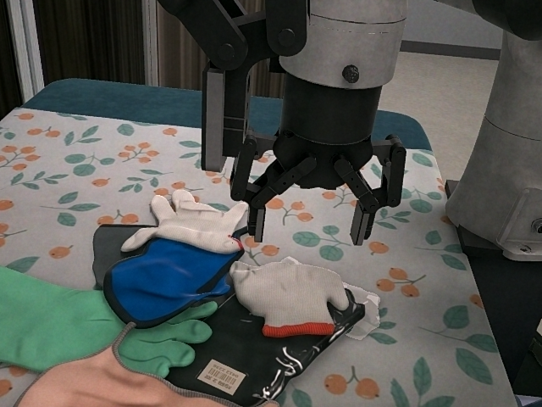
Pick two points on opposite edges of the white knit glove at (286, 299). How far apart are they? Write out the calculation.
Actual span ≈ 11.2 cm
Endpoints: (238, 298), (348, 301)
Apparent span = √((348 − 238)² + (301 − 298)²) = 110 px
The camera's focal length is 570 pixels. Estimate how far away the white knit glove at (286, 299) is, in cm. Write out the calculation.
Depth = focal length × actual span ÷ apparent span = 570 × 11.2 ÷ 110 = 58.0 cm
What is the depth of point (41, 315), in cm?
54.7
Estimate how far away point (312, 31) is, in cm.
38.6
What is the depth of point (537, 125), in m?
0.641
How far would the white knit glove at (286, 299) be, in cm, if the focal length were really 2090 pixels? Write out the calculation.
Depth = focal length × actual span ÷ apparent span = 2090 × 11.2 ÷ 110 = 212.8 cm
